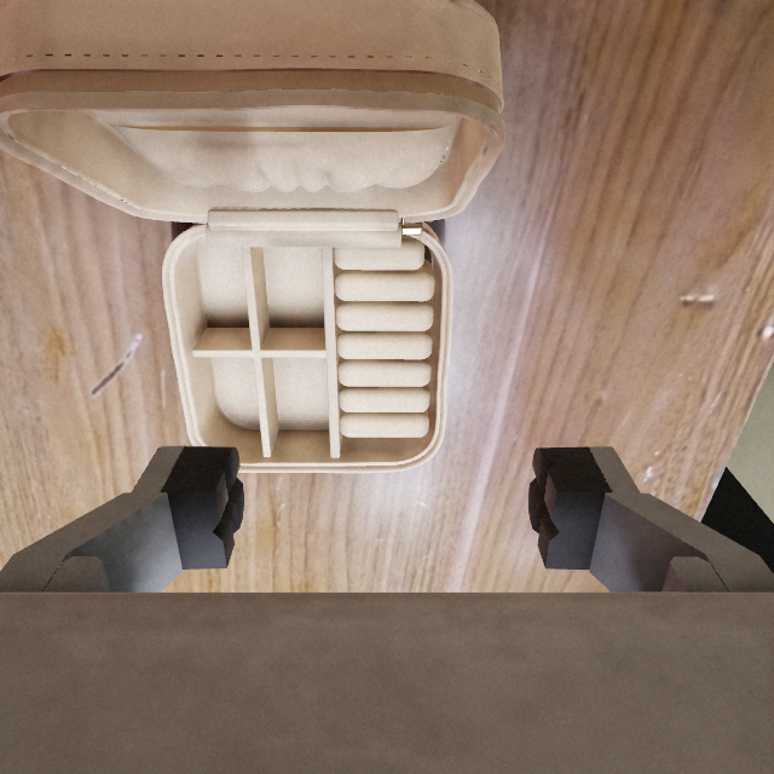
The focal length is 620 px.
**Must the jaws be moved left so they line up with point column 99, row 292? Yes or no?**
yes

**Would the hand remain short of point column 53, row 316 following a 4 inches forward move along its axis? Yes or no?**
yes

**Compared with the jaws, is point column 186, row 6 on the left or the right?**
I'm going with left.

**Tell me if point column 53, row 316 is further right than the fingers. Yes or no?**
no

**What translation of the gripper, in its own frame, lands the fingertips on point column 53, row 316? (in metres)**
It's 0.134 metres left, 0.016 metres down and 0.130 metres forward in the gripper's frame.

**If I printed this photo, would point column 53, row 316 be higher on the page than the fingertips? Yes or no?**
Yes.

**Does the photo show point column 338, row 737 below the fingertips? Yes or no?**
Yes.

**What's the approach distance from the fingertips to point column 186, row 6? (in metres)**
0.019 metres from the fingertips.

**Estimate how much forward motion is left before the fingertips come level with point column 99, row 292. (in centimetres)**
13.0 centimetres ahead.

